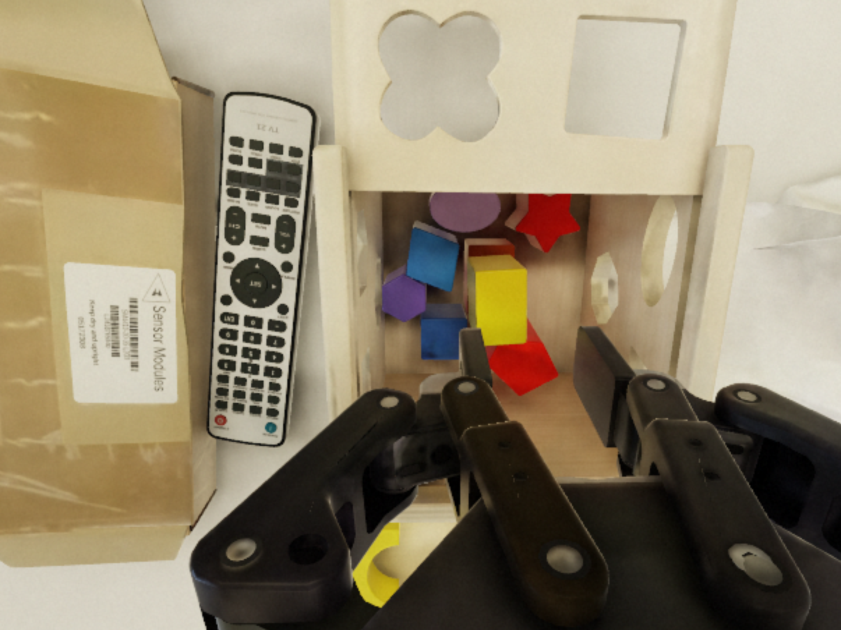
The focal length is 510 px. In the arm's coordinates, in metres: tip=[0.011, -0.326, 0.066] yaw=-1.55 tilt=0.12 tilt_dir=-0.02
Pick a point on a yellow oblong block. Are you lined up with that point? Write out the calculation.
Yellow oblong block: pixel (498, 298)
Spot straight below the gripper: (498, 302)
Gap right in the picture ≈ 0.000 m
Gap up in the picture ≈ 0.002 m
Picture right, in the arm's axes = (cos(yaw), sin(yaw)) = (cos(-1.55), sin(-1.55)) = (0.021, -1.000)
Picture up, in the arm's axes = (-sin(yaw), cos(yaw)) = (1.000, 0.021)
Move = gap right × picture right + gap up × picture up = 0.000 × (0.021, -1.000) + 0.002 × (1.000, 0.021) = (0.002, 0.000) m
Goal = tip + move = (0.011, -0.326) + (0.002, 0.000) = (0.013, -0.326) m
Distance to move = √(0.002² + 0.000²) = 0.002 m
Lined up (within 0.02 m)? 0.002 < 0.02, so yes
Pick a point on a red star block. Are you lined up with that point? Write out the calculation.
Red star block: pixel (541, 211)
Spot straight below the gripper: (498, 302)
Gap right in the picture ≈ 0.026 m
Gap up in the picture ≈ 0.039 m
Picture right, in the arm's axes = (cos(yaw), sin(yaw)) = (cos(-1.55), sin(-1.55)) = (0.021, -1.000)
Picture up, in the arm's axes = (-sin(yaw), cos(yaw)) = (1.000, 0.021)
Move = gap right × picture right + gap up × picture up = 0.026 × (0.021, -1.000) + 0.039 × (1.000, 0.021) = (0.040, -0.025) m
Goal = tip + move = (0.011, -0.326) + (0.040, -0.025) = (0.051, -0.351) m
Distance to move = √(0.040² + (-0.025)²) = 0.047 m
Lined up (within 0.02 m)? 0.047 ≥ 0.02, so no
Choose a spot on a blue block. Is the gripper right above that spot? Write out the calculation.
Blue block: pixel (435, 259)
Spot straight below the gripper: (498, 302)
Gap right in the picture ≈ -0.029 m
Gap up in the picture ≈ 0.016 m
Picture right, in the arm's axes = (cos(yaw), sin(yaw)) = (cos(-1.55), sin(-1.55)) = (0.021, -1.000)
Picture up, in the arm's axes = (-sin(yaw), cos(yaw)) = (1.000, 0.021)
Move = gap right × picture right + gap up × picture up = -0.029 × (0.021, -1.000) + 0.016 × (1.000, 0.021) = (0.015, 0.029) m
Goal = tip + move = (0.011, -0.326) + (0.015, 0.029) = (0.026, -0.297) m
Distance to move = √(0.015² + 0.029²) = 0.033 m
Lined up (within 0.02 m)? 0.033 ≥ 0.02, so no
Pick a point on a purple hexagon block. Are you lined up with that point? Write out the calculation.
Purple hexagon block: pixel (412, 304)
Spot straight below the gripper: (498, 302)
Gap right in the picture ≈ -0.041 m
Gap up in the picture ≈ -0.009 m
Picture right, in the arm's axes = (cos(yaw), sin(yaw)) = (cos(-1.55), sin(-1.55)) = (0.021, -1.000)
Picture up, in the arm's axes = (-sin(yaw), cos(yaw)) = (1.000, 0.021)
Move = gap right × picture right + gap up × picture up = -0.041 × (0.021, -1.000) + (-0.009) × (1.000, 0.021) = (-0.010, 0.041) m
Goal = tip + move = (0.011, -0.326) + (-0.010, 0.041) = (0.001, -0.285) m
Distance to move = √((-0.010)² + 0.041²) = 0.042 m
Lined up (within 0.02 m)? 0.042 ≥ 0.02, so no
